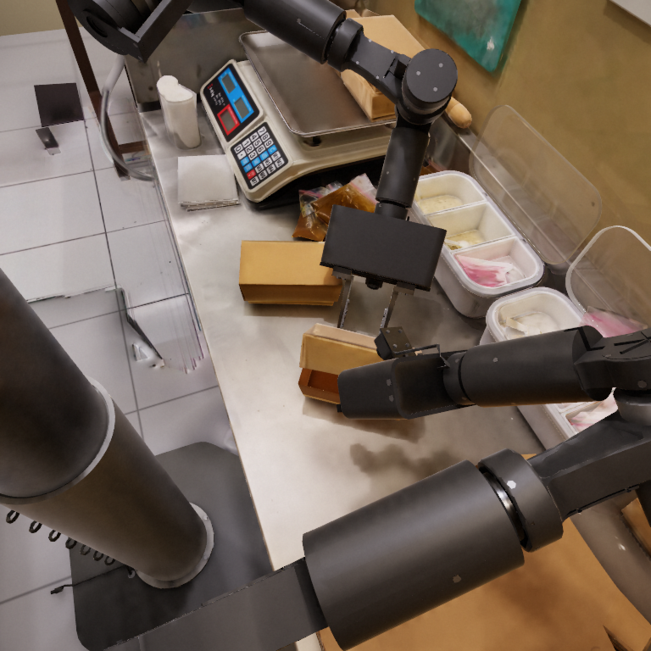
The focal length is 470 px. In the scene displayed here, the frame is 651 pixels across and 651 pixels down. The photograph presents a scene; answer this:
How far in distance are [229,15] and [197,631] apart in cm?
96.8

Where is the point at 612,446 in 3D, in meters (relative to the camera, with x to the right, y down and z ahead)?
(0.158, 0.067, 0.261)

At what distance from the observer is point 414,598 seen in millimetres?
231

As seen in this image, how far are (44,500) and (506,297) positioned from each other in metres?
0.63

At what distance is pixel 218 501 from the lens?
1.33m

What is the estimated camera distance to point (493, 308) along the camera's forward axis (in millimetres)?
624

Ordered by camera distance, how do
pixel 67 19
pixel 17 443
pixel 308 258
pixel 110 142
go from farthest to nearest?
pixel 110 142 → pixel 67 19 → pixel 308 258 → pixel 17 443

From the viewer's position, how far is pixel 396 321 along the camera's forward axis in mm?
695

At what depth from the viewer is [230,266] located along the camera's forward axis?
2.417ft

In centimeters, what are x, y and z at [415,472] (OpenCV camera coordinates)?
(10.9, 17.8, 57.1)

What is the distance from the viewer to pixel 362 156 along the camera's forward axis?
2.640 ft

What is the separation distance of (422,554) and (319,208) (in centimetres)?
62.0

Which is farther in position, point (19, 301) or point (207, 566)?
point (207, 566)

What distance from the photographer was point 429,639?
0.46 meters

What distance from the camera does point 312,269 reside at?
66.2cm

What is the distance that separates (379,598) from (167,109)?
0.86m

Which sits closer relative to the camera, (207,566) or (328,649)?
(328,649)
